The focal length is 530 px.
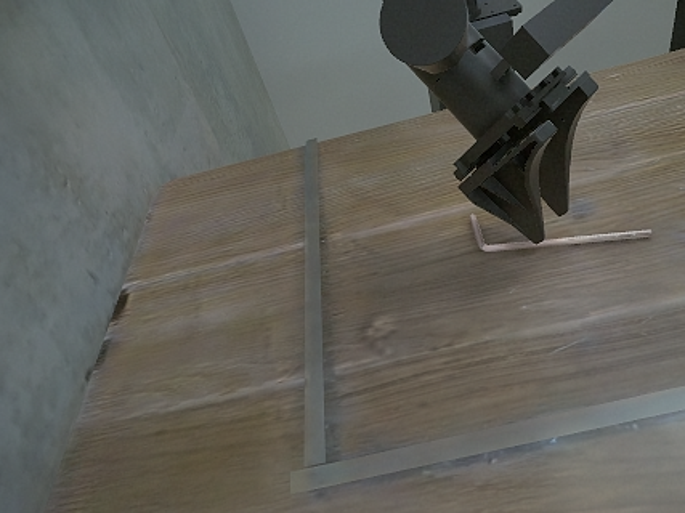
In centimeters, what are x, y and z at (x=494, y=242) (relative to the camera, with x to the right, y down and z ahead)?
(14.7, -1.3, 50.2)

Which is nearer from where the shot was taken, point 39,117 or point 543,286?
point 543,286

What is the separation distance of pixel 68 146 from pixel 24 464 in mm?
324

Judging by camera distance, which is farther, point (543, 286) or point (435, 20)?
point (543, 286)

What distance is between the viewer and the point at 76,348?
0.517 metres

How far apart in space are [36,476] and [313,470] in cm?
23.1

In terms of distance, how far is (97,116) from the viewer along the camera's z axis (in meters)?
0.651

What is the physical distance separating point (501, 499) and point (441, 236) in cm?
26.1

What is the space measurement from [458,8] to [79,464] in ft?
1.487

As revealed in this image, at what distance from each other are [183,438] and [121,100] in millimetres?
483

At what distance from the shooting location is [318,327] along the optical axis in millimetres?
484

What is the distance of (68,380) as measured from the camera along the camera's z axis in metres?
0.497

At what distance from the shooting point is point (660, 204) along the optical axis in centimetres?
48.0

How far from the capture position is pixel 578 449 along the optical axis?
1.130 feet

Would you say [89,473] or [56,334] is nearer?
[89,473]

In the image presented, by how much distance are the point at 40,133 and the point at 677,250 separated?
1.999 ft

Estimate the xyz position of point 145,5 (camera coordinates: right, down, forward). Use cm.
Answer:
(-31.8, -40.6, 86.9)

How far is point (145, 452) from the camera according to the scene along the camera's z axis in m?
0.437

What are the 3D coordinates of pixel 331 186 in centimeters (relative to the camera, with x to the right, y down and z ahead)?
(-1.3, -8.5, 64.2)

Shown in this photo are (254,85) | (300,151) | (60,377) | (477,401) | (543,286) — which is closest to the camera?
(477,401)

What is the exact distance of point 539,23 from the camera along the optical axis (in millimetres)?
322

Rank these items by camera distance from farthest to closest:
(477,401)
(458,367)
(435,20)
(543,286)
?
1. (543,286)
2. (458,367)
3. (477,401)
4. (435,20)

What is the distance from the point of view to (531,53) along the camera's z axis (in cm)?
32.2
